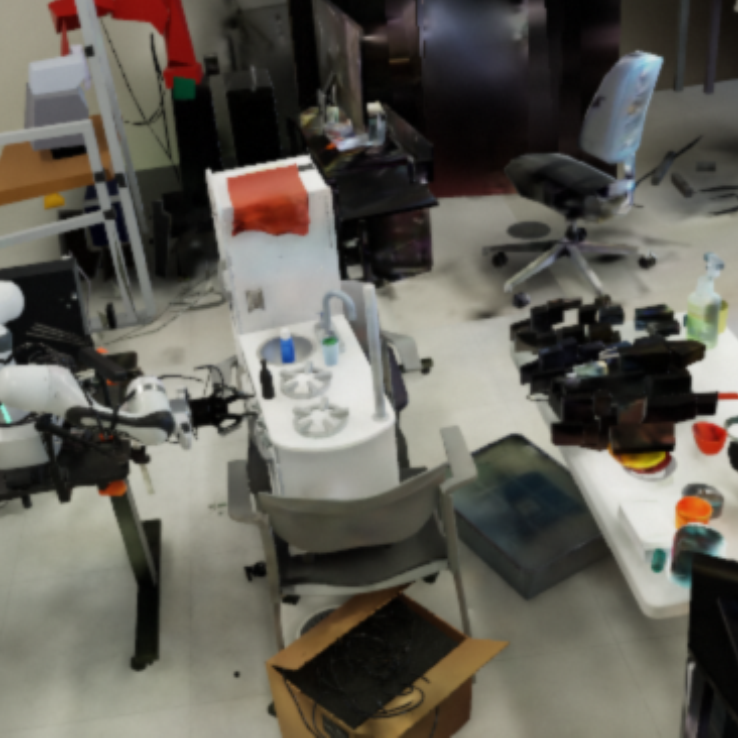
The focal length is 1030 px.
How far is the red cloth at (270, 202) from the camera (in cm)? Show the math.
Actual span ≈ 19.8 cm
Opposite edges: (232, 207), (308, 198)
Span in pixels = sqrt((308 - 232)^2 + (207 - 198)^2) = 77 px
Depth = focal length * actual span / span in pixels = 1030 * 19.8 / 77 = 264.9 cm
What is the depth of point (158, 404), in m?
2.452
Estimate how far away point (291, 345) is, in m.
2.744
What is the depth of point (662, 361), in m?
2.760
